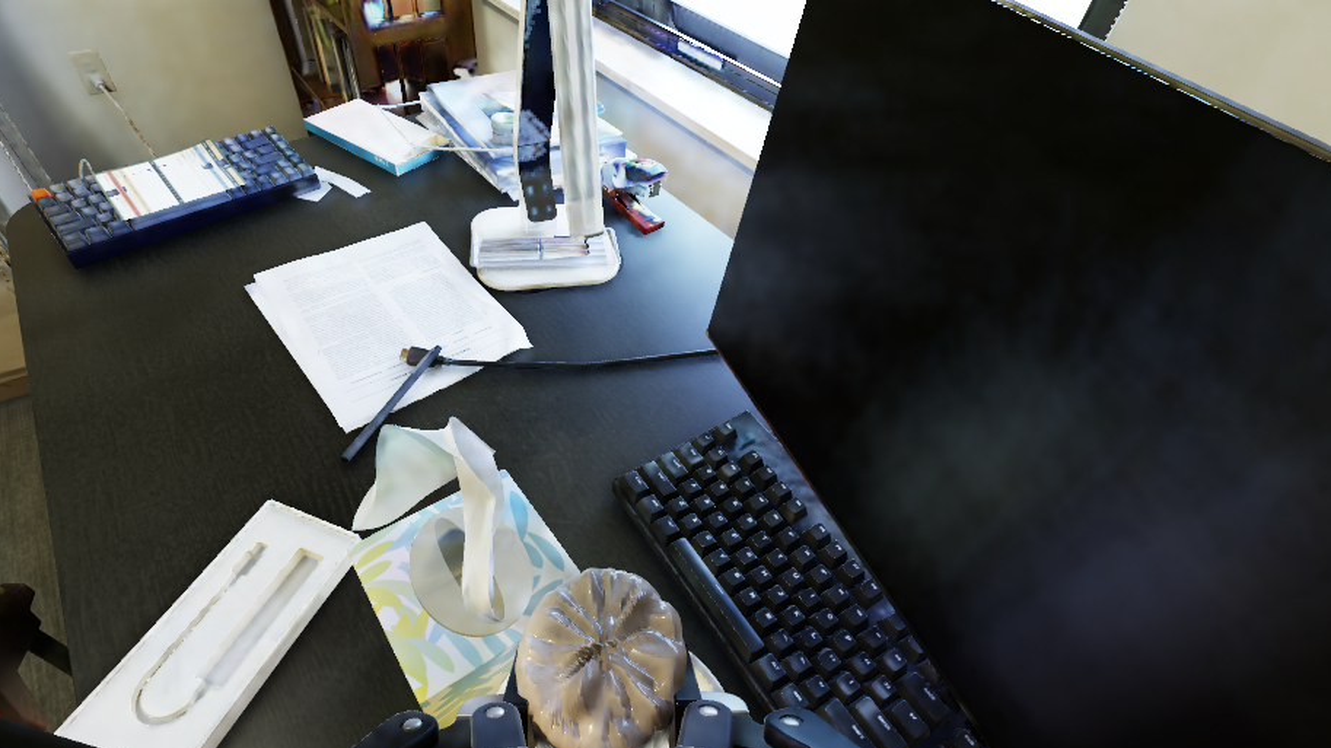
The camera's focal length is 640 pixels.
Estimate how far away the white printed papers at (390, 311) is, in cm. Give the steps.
True size ≈ 22.3 cm
Edges: (294, 357), (469, 274)
Size in the image = √((469 − 294)² + (357 − 274)²) = 194 px
Distance = focal length × true size ÷ size in the image = 640 × 22.3 ÷ 194 = 73.6 cm
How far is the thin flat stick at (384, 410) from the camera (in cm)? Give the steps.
True size ≈ 15.6 cm
Edges: (342, 461), (439, 345)
Size in the image = √((439 − 342)² + (461 − 345)²) = 151 px
Distance = focal length × true size ÷ size in the image = 640 × 15.6 ÷ 151 = 66.1 cm
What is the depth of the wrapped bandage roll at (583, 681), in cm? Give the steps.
True size ≈ 4.5 cm
Edges: (516, 681), (683, 681)
Size in the image = 683 − 516 = 167 px
Distance = focal length × true size ÷ size in the image = 640 × 4.5 ÷ 167 = 17.2 cm
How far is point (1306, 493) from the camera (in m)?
0.220
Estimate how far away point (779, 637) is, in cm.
46.9
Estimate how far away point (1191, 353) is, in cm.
24.3
